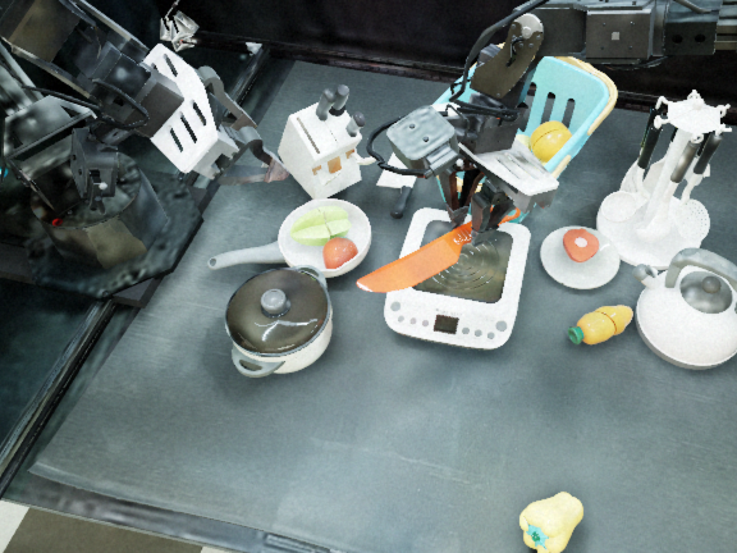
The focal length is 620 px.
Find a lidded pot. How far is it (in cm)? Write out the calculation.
Position in the image: (285, 323)
Edge pixels: (225, 312), (330, 312)
Size in the image = 330 − 225 = 105 px
Physical size ≈ 11.4 cm
Distance from the camera = focal length × physical size / size in the image = 620 × 11.4 / 105 = 67.3 cm
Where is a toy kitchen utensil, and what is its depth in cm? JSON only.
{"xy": [703, 161], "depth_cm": 69.9}
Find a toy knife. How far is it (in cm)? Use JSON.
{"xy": [424, 269], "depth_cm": 63.6}
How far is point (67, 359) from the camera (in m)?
0.70
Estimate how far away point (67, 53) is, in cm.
84.0
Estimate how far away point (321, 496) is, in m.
0.63
